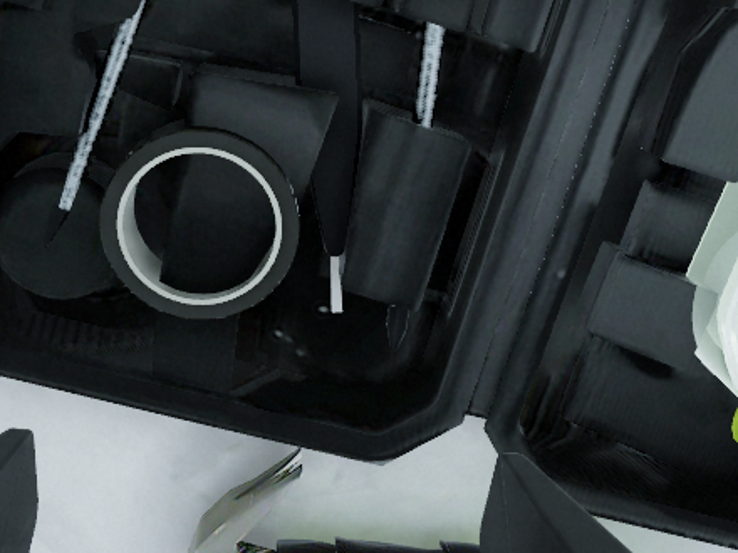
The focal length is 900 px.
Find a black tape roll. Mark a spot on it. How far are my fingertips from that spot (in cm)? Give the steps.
Where the fingertips would meet: pixel (261, 482), depth ≈ 11.1 cm
Black tape roll: pixel (124, 247), depth ≈ 23.1 cm
Ahead = object depth - fingertip depth = 23.1 - 11.1 = 12.0 cm
Right of the fingertips ≈ -3.9 cm
Down from the fingertips ≈ -2.5 cm
Distance = √(ahead² + right² + down²) = √(12.0² + (-3.9)² + (-2.5)²) = 12.9 cm
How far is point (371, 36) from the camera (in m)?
0.228
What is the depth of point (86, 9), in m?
0.219
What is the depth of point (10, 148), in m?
0.250
